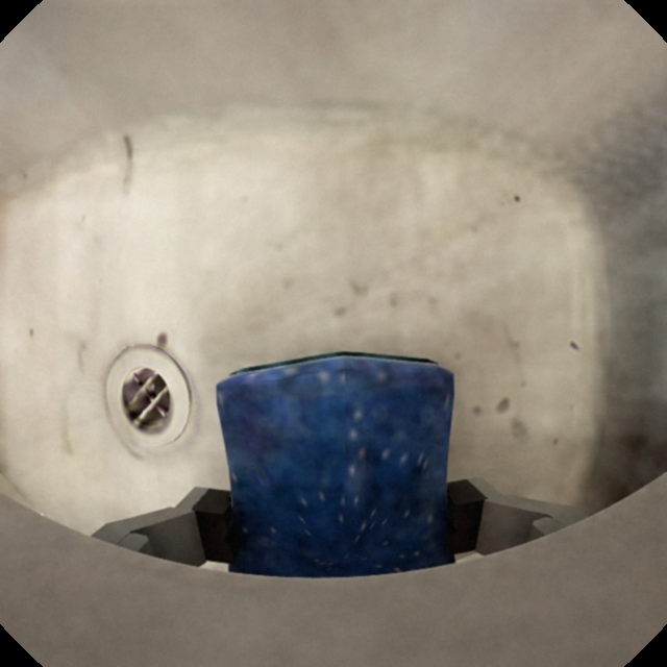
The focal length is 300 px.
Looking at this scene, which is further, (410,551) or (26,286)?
(26,286)

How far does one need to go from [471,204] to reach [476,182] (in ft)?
0.038

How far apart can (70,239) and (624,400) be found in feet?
0.987

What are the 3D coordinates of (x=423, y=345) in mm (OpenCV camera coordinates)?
(39, 5, 127)

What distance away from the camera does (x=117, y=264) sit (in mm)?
123

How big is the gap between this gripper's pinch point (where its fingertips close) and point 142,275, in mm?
130

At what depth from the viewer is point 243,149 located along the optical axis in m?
0.114

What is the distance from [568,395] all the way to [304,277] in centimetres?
14.5

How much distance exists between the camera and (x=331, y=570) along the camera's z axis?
0.222 ft

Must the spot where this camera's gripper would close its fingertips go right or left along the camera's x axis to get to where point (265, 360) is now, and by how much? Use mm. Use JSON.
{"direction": "left", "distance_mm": 32}

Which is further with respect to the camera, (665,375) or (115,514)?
(115,514)

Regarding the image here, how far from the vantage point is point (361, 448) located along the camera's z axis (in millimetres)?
69

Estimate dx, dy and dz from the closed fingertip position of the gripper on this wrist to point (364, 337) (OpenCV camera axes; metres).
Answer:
(0.011, -0.053, 0.045)

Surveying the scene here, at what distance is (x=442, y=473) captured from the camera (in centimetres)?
7.0

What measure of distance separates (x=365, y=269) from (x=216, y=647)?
12.6 cm

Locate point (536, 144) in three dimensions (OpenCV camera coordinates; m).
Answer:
(0.100, -0.093, 0.106)

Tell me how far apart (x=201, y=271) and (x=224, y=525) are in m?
0.102

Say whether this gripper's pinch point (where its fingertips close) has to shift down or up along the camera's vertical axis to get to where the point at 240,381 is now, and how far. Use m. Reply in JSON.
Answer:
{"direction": "up", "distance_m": 0.043}

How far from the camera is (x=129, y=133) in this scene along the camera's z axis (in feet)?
0.346

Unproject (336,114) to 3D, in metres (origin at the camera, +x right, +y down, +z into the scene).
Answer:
(0.001, -0.093, 0.107)

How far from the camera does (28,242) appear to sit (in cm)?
11.8

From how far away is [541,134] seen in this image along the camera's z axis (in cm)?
9.9

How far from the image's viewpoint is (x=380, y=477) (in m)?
0.069

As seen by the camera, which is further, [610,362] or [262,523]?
[610,362]

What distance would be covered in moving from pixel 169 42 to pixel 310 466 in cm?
14.4
